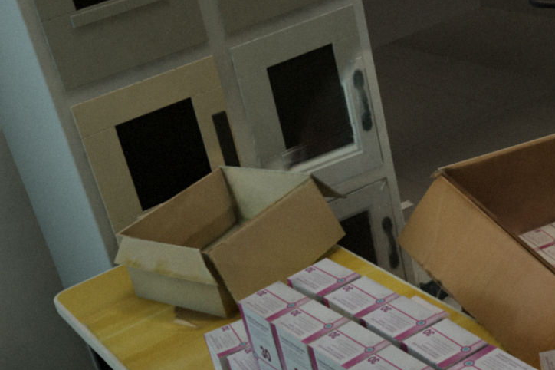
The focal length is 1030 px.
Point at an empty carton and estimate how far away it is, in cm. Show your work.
Position in the image: (247, 240)
Endpoints: (144, 297), (320, 179)
Size in pixels = sqrt((320 - 144)^2 + (297 - 179)^2) = 212 px
True size ≈ 30.1 cm
Distance from the camera = focal length * true size / size in pixels = 1030 * 30.1 / 212 = 146.2 cm
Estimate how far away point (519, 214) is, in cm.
156.5
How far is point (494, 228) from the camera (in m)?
1.31
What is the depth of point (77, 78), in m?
1.46
